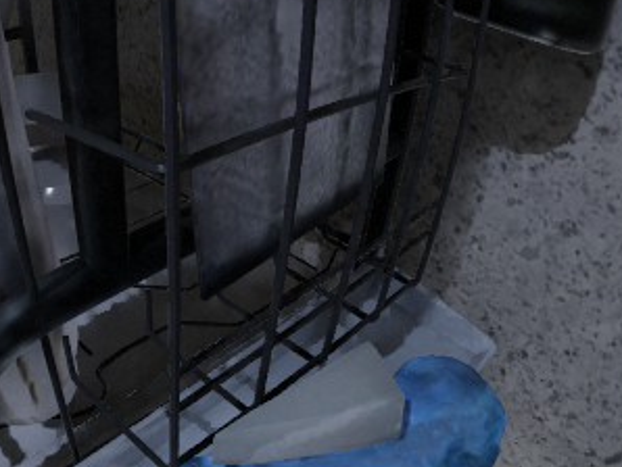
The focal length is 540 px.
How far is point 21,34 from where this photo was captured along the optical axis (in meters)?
0.455

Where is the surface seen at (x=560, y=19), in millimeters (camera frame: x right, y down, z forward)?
(86, -72, 162)

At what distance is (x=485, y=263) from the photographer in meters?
0.288

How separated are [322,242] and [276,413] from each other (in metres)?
0.237

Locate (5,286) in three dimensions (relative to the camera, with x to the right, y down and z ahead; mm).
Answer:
(-81, 13, 128)

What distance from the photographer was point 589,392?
26.5 centimetres

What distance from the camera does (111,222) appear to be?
13.8cm

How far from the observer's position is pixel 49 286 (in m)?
0.135

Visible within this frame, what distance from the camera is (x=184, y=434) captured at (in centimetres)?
19.7

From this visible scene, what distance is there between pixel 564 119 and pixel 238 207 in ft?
0.568

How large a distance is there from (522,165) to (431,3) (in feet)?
0.287

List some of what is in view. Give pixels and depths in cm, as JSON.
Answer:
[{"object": "sponge", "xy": [368, 415], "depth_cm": 13.8}]

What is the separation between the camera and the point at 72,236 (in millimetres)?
273

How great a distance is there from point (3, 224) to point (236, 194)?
60mm

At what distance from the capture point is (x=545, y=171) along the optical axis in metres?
0.248
